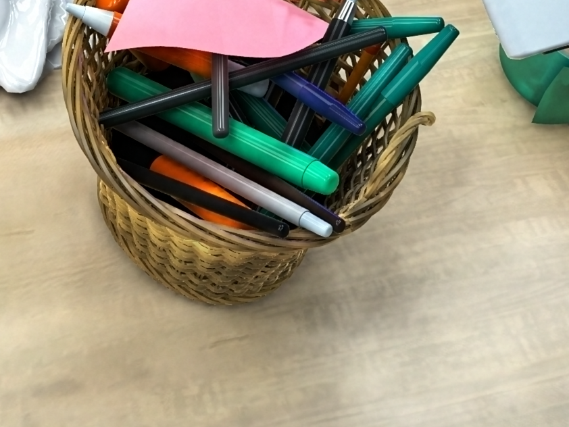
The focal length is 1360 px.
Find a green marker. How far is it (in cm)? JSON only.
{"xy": [271, 148], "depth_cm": 63.2}
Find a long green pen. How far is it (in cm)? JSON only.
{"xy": [435, 48], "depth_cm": 64.5}
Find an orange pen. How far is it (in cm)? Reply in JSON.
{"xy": [357, 73], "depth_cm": 67.9}
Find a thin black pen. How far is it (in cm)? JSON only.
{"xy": [334, 45], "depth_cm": 64.9}
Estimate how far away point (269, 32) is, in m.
0.652
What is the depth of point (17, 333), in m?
0.676
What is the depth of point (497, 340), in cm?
72.0
